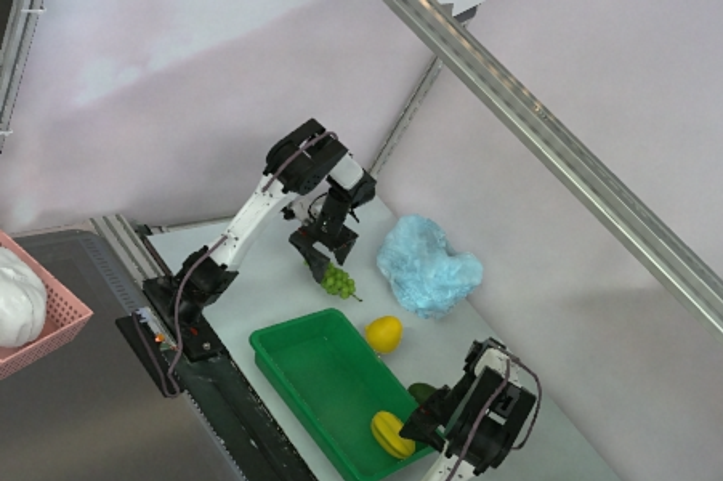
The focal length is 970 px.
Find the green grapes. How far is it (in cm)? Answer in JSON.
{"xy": [339, 282], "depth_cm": 212.0}
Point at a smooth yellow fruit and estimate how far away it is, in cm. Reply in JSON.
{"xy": [387, 326], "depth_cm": 207.0}
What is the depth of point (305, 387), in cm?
192.3
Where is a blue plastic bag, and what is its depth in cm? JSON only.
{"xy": [409, 254], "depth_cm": 230.6}
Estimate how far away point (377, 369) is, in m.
1.987
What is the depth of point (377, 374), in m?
1.987
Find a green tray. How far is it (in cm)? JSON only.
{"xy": [348, 390], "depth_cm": 197.6}
